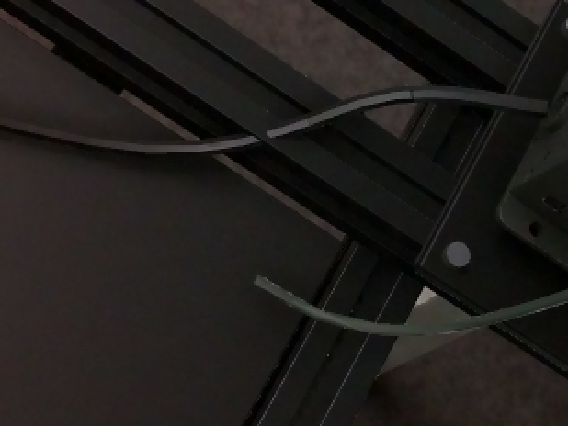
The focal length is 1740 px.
From this vantage point, how far off is the spot at pixel (486, 392)?
1. 142.9 centimeters
2. 71.8 centimeters
1. 142.9 centimeters
I'd like the distance from the camera to the spot at pixel (533, 15).
1. 153.8 centimeters
2. 277.2 centimeters
1. 153.8 centimeters
What is the distance between the camera and the spot at pixel (504, 379)?
1. 143.7 centimeters
2. 229.7 centimeters
3. 367.0 centimeters
1. 143.7 centimeters
Estimate the camera's range to the spot at pixel (517, 171).
1. 59.8 centimeters
2. 118.4 centimeters
1. 59.8 centimeters
Estimate the camera's range to the spot at pixel (559, 153).
1. 597.7 centimeters
2. 272.4 centimeters
3. 56.6 centimeters
4. 124.2 centimeters
3. 56.6 centimeters
How far back from the lens is the spot at pixel (221, 217)?
1. 117.6 centimeters
2. 61.1 centimeters
2. 61.1 centimeters
